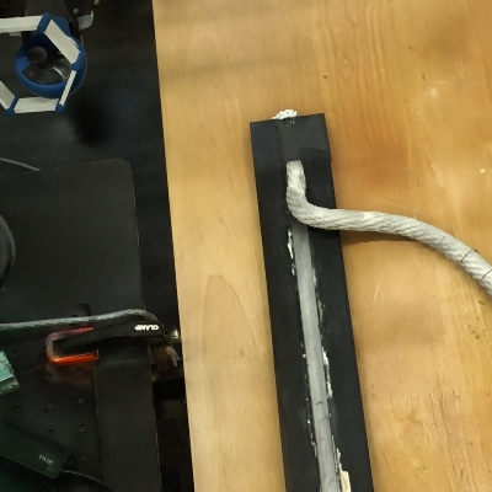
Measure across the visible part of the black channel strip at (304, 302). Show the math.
Physical span: about 6.6 cm
Opposite edges: (269, 306), (347, 298)
Span in pixels = sqrt((347 - 269)^2 + (306 - 298)^2) = 78 px
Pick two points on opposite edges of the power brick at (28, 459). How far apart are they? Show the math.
Physical span: about 2.9 cm
Opposite edges: (23, 472), (38, 439)
Span in pixels = sqrt((38 - 23)^2 + (472 - 439)^2) = 36 px
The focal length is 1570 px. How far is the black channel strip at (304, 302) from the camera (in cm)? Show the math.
Distance from the camera = focal length * physical span / span in pixels = 1570 * 6.6 / 78 = 132.8 cm
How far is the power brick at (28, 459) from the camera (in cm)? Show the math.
Distance from the camera = focal length * physical span / span in pixels = 1570 * 2.9 / 36 = 126.5 cm
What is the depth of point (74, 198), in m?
1.39
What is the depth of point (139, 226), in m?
2.25
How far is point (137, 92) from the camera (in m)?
2.38
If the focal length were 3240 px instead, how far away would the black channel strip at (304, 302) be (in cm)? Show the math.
Distance from the camera = focal length * physical span / span in pixels = 3240 * 6.6 / 78 = 274.2 cm
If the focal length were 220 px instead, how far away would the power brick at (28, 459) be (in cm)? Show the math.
Distance from the camera = focal length * physical span / span in pixels = 220 * 2.9 / 36 = 17.7 cm
